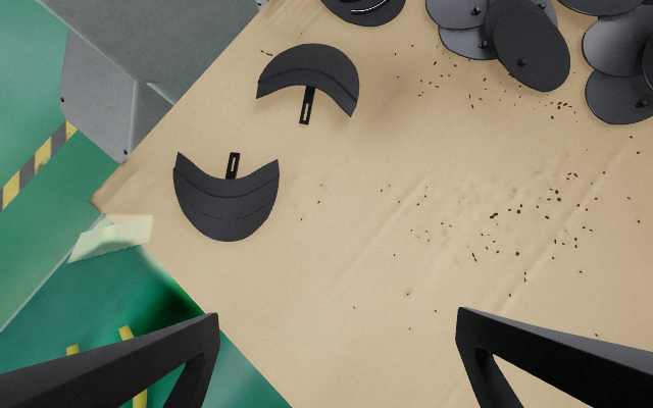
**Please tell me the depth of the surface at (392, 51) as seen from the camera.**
26 centimeters

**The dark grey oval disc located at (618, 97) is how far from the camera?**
25 centimeters

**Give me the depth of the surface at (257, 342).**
23 centimeters

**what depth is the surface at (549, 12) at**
26 centimeters

